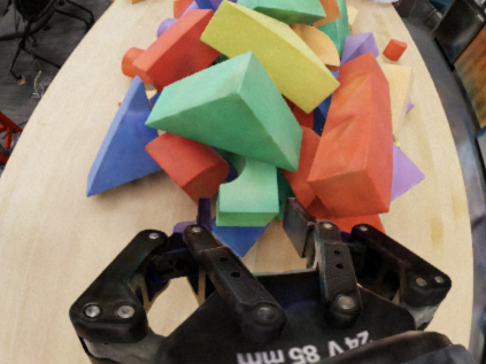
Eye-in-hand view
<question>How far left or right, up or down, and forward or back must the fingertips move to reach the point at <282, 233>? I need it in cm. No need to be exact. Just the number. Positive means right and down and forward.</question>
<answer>[4, 5, 4]</answer>
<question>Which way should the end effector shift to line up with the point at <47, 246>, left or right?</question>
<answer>left</answer>
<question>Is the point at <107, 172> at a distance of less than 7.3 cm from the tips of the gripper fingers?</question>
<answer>no</answer>
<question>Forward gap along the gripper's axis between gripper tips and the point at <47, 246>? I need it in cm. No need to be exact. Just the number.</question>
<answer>3</answer>
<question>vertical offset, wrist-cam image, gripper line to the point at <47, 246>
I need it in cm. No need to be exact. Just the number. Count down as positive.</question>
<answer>5</answer>
